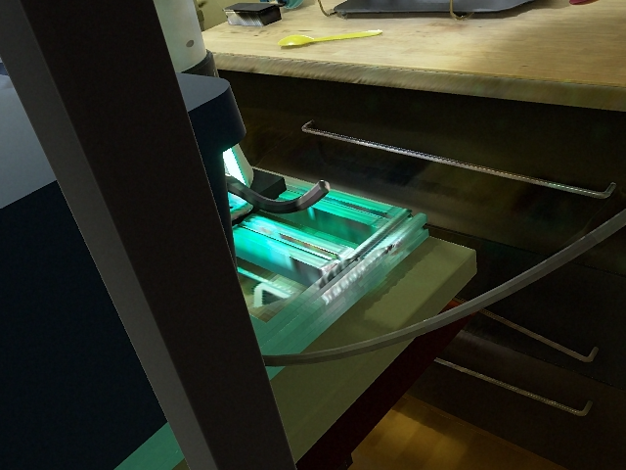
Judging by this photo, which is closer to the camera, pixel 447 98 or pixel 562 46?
pixel 562 46

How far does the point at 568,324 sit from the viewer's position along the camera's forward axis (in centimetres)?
85.9

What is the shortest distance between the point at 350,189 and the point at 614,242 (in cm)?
41.4

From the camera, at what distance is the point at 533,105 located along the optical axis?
2.363 feet

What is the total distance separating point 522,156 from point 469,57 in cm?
14.2

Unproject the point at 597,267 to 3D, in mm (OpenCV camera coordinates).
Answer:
(367, 42, 781)

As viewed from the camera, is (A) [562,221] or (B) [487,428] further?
(B) [487,428]

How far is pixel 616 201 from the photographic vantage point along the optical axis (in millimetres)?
716

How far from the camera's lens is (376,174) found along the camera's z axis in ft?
3.12

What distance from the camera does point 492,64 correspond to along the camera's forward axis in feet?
2.36

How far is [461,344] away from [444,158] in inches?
13.92

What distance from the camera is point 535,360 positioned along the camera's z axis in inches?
36.95

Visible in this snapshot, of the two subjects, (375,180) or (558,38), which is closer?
(558,38)

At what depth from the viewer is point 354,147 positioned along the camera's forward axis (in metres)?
0.95

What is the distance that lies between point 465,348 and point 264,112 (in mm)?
531

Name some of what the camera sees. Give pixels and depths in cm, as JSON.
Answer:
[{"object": "yellow spoon", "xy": [286, 40], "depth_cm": 92.6}]

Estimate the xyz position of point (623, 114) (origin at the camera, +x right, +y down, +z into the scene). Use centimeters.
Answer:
(33.9, -13.2, 65.9)

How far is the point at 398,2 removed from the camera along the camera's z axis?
3.267 feet
